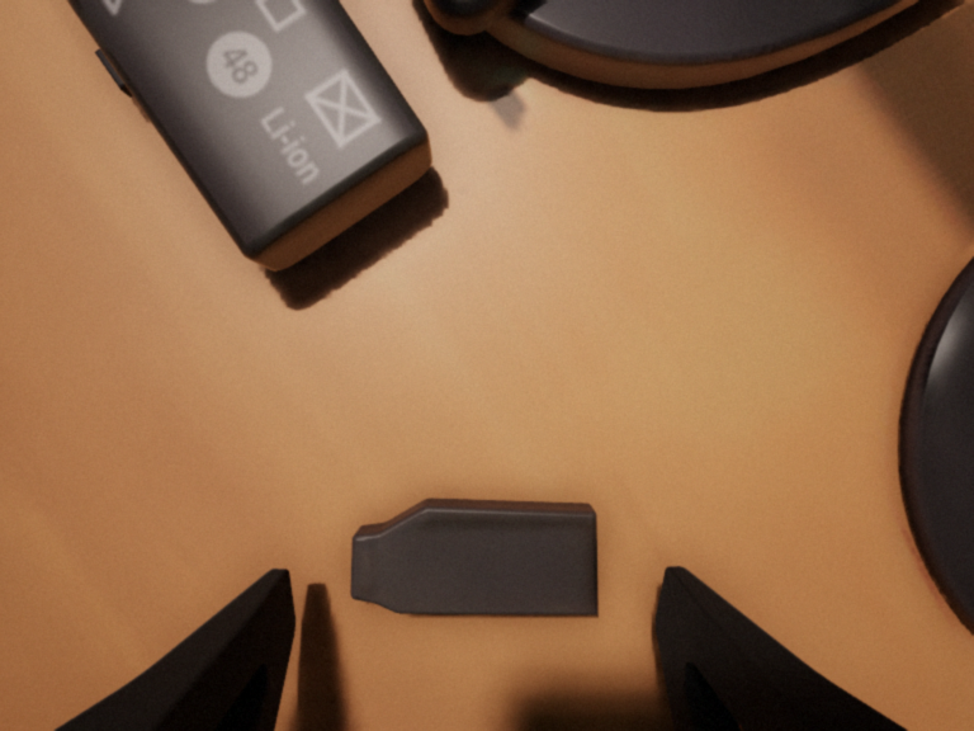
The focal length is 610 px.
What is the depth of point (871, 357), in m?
0.124
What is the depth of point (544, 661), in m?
0.123
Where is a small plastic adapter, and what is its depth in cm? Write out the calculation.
Pixel: (534, 564)
Opposite edges: (351, 555), (597, 555)
Apparent size = 597 - 351 = 246 px
True size ≈ 4.6 cm
Depth = focal length * true size / apparent size = 610 * 4.6 / 246 = 11.4 cm
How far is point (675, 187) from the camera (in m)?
0.123
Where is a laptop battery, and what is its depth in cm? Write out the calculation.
Pixel: (326, 122)
Opposite edges: (165, 143), (349, 17)
Apparent size = sqrt((349 - 165)^2 + (143 - 17)^2) = 223 px
True size ≈ 3.7 cm
Depth = focal length * true size / apparent size = 610 * 3.7 / 223 = 10.1 cm
